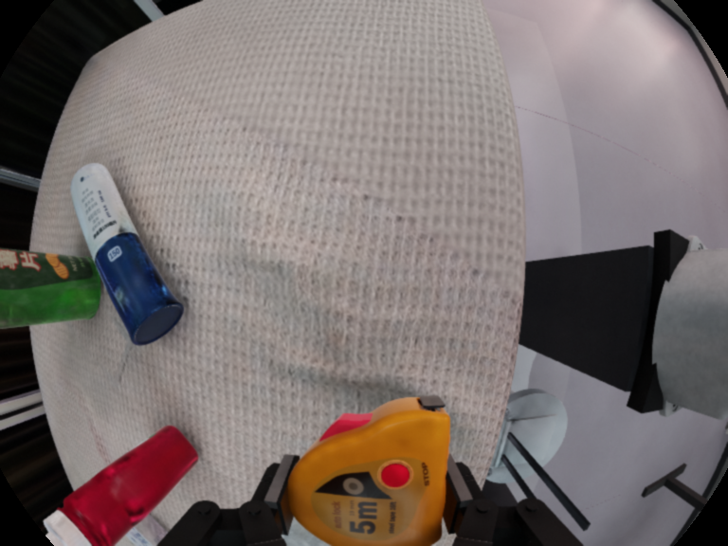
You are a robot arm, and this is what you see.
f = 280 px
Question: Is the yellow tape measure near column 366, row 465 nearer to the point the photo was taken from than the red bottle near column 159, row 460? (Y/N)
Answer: Y

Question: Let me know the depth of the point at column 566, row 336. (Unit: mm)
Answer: 292 millimetres

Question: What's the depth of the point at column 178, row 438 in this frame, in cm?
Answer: 17 centimetres

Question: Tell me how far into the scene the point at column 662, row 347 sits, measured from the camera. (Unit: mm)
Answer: 142 millimetres

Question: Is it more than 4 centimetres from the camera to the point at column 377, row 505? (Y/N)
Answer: Y

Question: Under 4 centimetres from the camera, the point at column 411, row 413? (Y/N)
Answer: N

